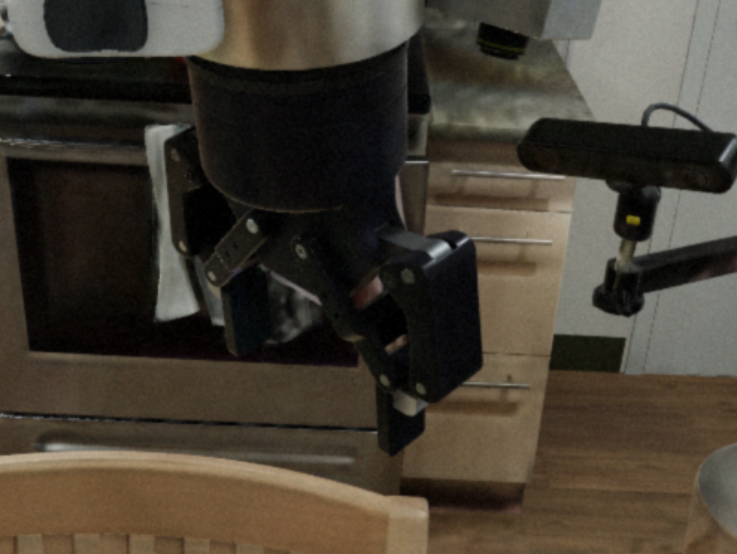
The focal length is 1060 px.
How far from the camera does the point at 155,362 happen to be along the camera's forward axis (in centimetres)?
190.2

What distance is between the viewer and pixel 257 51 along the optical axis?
1.050 ft

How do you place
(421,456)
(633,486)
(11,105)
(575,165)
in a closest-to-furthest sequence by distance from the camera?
(575,165) → (11,105) → (421,456) → (633,486)

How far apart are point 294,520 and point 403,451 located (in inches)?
49.46

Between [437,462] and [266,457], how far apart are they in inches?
13.52

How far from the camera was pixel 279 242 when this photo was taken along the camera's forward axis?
408mm

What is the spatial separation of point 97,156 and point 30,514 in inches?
36.13

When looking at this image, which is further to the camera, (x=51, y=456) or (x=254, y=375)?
(x=254, y=375)

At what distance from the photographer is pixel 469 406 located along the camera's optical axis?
79.85 inches

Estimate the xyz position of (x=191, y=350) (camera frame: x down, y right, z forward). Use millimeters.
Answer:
(129, -312, 1888)

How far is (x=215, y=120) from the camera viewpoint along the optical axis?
35.2 cm

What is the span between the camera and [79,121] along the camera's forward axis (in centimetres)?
173.2

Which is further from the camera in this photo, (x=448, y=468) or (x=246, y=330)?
(x=448, y=468)

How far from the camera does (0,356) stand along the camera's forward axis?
1.900 metres

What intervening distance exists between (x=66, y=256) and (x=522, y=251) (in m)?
0.785

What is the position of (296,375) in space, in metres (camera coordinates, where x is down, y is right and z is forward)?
(0.177, -0.130, 1.913)

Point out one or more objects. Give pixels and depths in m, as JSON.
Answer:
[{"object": "wooden chair", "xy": [227, 518], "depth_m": 0.865}]

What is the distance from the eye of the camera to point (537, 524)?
217.0cm
